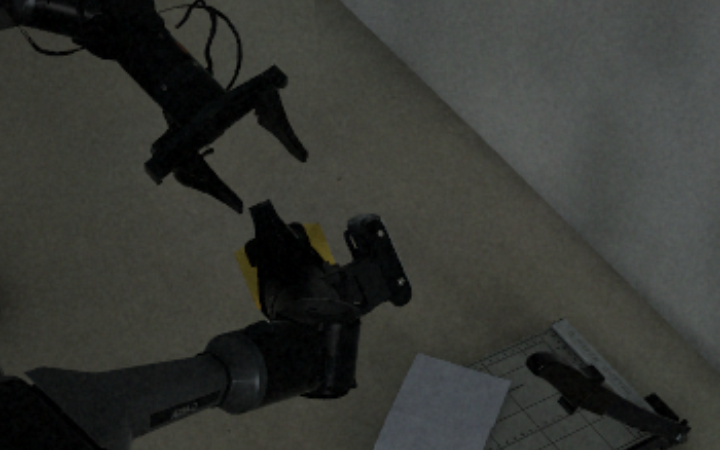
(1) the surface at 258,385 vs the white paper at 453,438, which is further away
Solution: The white paper at 453,438.
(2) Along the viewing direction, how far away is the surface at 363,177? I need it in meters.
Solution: About 1.6 meters.
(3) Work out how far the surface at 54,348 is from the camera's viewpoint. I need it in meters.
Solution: About 1.4 meters.
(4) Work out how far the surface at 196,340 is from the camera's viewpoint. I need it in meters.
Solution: About 1.4 meters.
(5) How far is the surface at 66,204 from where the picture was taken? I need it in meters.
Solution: About 1.6 meters.
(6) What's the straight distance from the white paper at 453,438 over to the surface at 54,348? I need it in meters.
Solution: About 0.5 meters.
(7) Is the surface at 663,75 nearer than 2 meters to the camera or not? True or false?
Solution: True.
